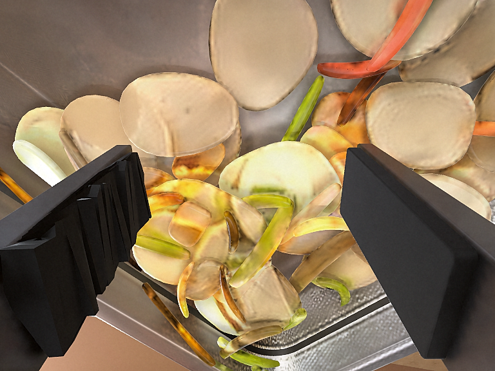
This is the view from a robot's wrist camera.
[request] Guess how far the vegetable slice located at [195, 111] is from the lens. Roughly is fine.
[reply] Estimated at 13 centimetres.
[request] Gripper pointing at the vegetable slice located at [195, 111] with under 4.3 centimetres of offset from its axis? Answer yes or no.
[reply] Yes
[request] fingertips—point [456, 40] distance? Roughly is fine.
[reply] Something like 10 centimetres.
